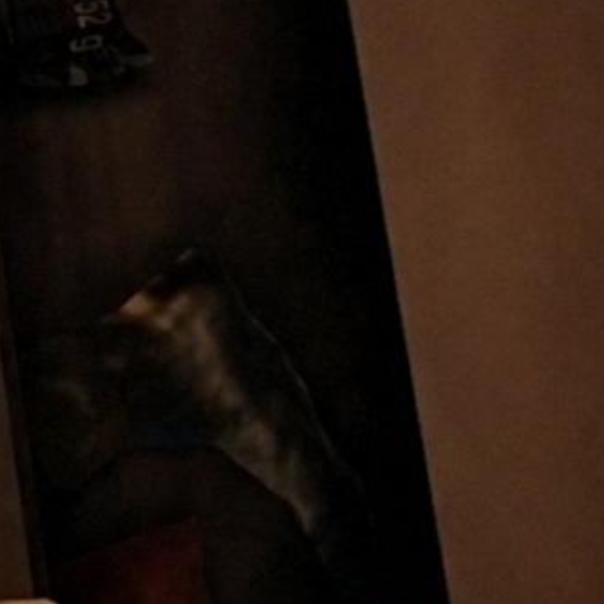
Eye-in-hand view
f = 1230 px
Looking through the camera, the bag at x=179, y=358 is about 412 millimetres away.
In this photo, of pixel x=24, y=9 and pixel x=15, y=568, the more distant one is pixel x=24, y=9.
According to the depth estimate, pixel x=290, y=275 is 512 millimetres from the camera.
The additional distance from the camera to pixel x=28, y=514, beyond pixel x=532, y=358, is 113 millimetres.
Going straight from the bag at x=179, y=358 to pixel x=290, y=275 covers 111 millimetres.
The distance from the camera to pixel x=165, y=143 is 463 millimetres.
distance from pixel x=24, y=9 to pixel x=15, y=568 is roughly 201 millimetres
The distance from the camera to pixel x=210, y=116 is 486 millimetres.
